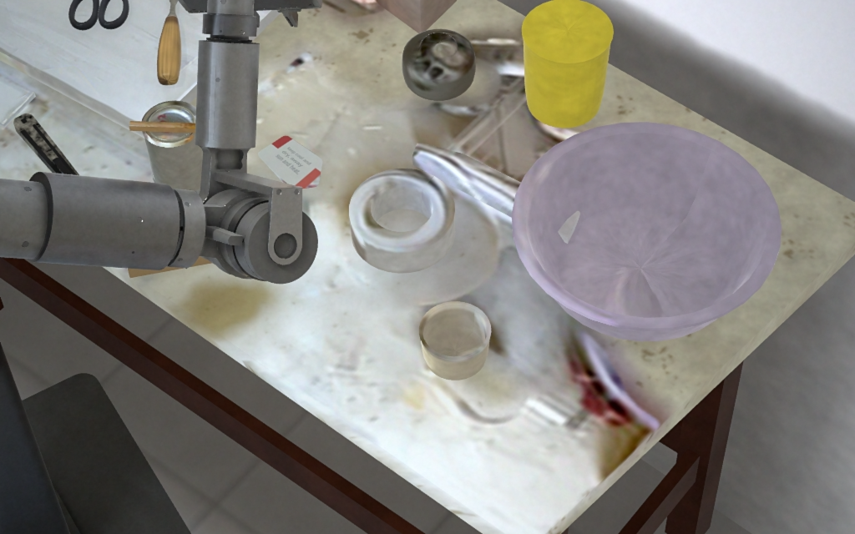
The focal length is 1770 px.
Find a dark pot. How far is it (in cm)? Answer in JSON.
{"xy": [432, 73], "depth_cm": 214.3}
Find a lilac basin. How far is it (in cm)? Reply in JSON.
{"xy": [638, 268], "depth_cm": 199.8}
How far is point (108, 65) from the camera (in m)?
2.160
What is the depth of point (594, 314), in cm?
185.5
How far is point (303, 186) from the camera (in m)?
2.092
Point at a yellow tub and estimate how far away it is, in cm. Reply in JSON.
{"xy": [572, 62], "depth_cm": 204.3}
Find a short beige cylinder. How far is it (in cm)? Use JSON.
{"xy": [441, 329], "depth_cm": 194.7}
